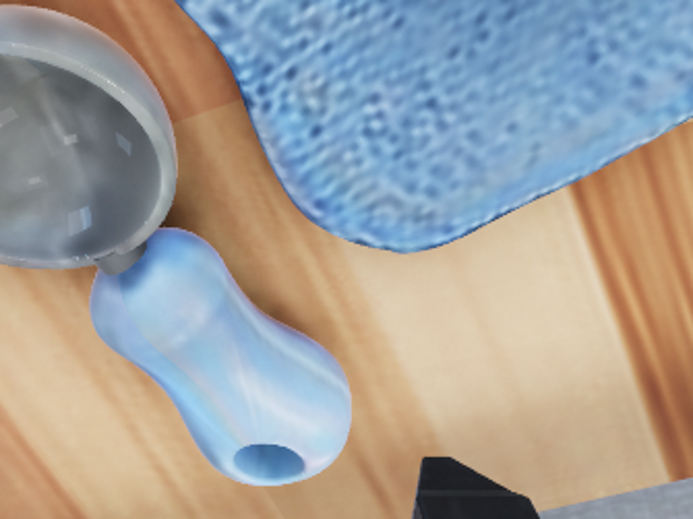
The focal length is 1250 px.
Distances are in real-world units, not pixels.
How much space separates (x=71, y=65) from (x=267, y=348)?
52mm

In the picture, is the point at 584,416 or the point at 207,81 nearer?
the point at 207,81

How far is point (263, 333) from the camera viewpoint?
0.541 ft

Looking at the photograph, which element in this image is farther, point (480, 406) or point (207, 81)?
point (480, 406)

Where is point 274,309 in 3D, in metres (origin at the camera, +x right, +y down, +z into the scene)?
(-0.010, 0.007, 0.180)

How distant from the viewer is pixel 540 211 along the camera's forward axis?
0.555ft

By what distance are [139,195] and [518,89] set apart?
0.154 feet

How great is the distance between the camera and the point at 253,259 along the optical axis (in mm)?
174

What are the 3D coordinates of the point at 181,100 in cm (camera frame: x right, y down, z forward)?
(-2.1, -2.0, 15.6)

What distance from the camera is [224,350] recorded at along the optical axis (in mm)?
159

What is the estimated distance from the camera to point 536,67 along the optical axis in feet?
0.482

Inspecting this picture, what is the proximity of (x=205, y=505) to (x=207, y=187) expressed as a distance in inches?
2.60

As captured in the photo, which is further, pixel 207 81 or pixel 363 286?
pixel 363 286

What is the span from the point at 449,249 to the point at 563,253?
1.5 centimetres

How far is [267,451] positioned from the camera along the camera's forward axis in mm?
180

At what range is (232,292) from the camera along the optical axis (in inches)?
6.29

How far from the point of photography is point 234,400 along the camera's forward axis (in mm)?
164

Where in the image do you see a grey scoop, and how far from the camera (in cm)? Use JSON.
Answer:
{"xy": [75, 189], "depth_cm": 15.6}
